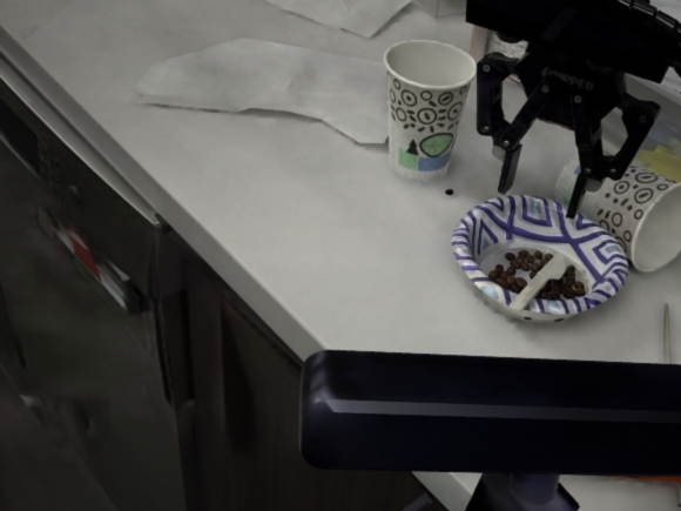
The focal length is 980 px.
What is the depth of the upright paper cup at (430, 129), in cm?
93.2
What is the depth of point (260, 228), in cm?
87.4
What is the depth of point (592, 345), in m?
0.810
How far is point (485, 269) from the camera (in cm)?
86.2
